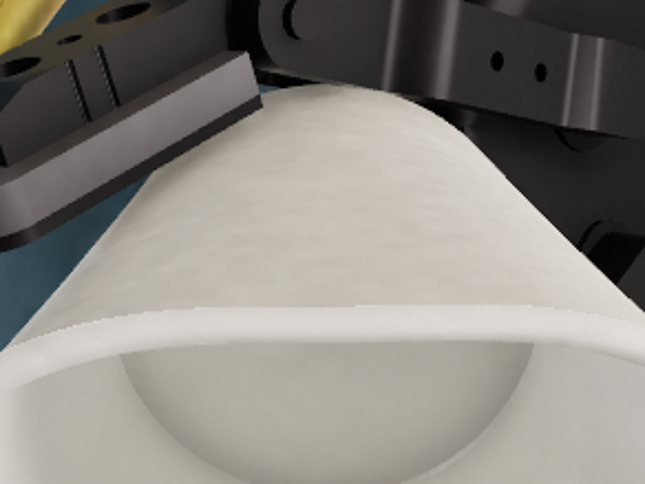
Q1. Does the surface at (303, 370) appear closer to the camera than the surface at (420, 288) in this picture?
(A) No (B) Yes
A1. (A)

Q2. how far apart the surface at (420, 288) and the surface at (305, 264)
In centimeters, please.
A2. 1.0 centimeters

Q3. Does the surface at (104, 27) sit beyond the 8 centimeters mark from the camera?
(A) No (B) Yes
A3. (B)

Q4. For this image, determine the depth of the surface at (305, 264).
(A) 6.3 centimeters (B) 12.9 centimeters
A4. (B)

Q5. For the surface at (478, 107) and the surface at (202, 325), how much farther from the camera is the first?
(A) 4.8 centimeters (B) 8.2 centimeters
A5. (B)

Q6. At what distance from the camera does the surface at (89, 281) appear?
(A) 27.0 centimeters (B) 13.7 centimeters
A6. (B)

